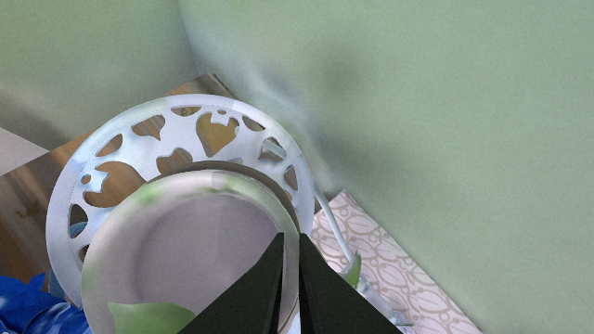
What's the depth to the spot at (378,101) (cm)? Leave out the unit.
21.3

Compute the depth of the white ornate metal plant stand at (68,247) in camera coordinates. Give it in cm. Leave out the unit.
16.9

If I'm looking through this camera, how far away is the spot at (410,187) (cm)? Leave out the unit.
25.2

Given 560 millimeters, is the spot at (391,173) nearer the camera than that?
Yes.

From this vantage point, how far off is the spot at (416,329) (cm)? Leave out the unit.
33.5

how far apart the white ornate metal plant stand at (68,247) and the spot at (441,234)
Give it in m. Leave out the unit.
0.353

